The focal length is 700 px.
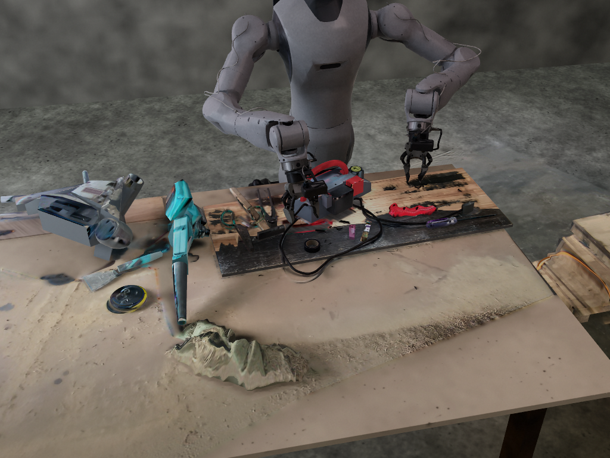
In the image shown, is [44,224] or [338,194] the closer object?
[44,224]

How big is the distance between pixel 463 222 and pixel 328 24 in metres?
0.755

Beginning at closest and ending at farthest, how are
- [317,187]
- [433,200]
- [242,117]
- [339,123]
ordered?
1. [317,187]
2. [242,117]
3. [433,200]
4. [339,123]

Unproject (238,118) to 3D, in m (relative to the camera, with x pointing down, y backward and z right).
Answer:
(-0.331, -2.089, -0.199)

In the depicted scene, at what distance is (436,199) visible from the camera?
2265 mm

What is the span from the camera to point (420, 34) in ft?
7.691

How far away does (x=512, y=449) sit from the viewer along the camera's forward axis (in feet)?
6.262

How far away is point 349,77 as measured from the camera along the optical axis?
2.363 meters

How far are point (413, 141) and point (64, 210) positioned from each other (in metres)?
1.038

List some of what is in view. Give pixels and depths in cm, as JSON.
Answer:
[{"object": "green handled scissors", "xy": [243, 229], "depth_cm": 210.5}, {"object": "teal cordless blower", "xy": [181, 209], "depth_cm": 196.7}, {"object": "purple handled screwdriver", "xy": [452, 220], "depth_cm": 213.5}, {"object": "teal handled scraper", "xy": [102, 279], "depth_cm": 195.5}, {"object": "black power cord", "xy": [291, 266], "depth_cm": 195.4}, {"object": "wood handled hammer", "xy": [268, 233], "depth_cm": 209.3}]

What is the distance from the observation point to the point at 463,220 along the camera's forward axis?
7.077ft

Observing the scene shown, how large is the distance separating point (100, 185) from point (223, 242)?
15.43 inches

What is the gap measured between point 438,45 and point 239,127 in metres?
0.774

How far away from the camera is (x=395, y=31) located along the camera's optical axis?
231.3 cm

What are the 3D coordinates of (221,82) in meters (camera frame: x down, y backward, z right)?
(-0.463, -2.206, -0.263)

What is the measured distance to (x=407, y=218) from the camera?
2.178m

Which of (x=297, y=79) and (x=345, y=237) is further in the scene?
(x=297, y=79)

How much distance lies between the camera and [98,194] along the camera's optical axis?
2.010 meters
